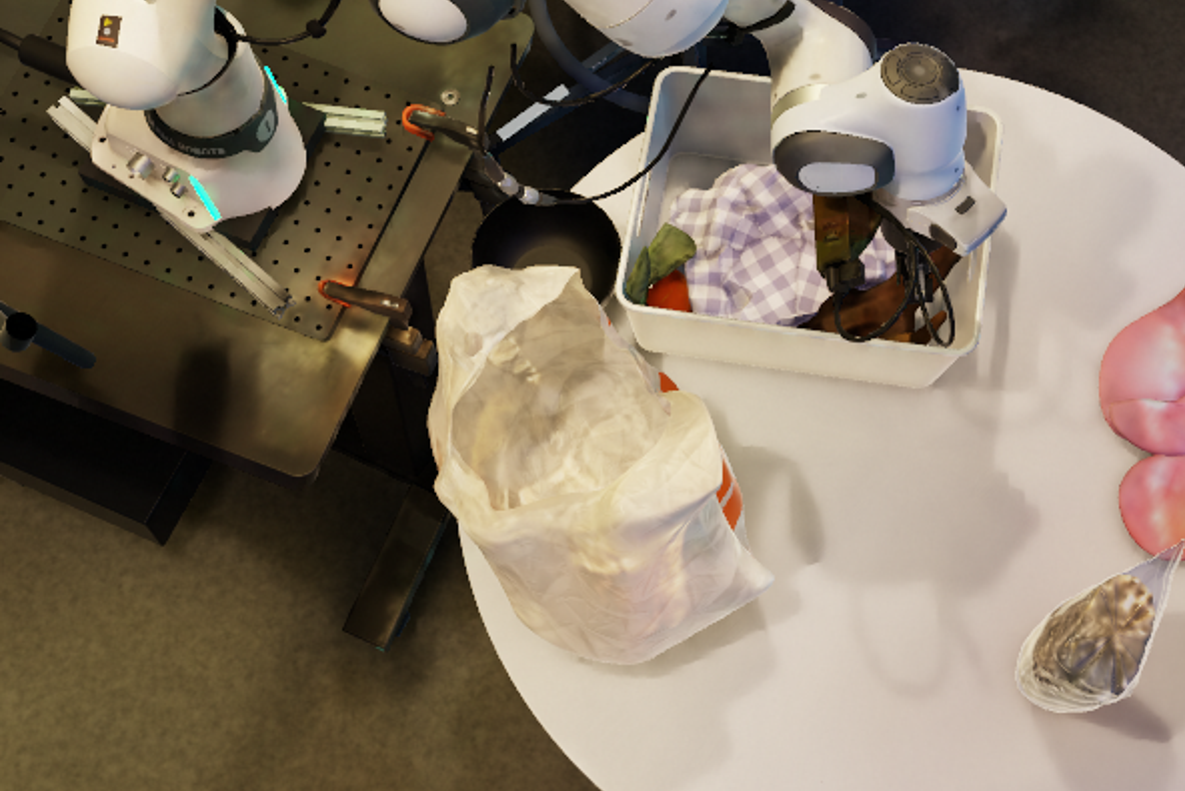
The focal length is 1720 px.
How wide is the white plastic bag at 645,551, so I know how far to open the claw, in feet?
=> 0.8 ft
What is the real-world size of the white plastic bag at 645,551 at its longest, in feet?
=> 1.4 ft
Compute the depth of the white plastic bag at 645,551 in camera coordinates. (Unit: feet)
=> 5.3 ft
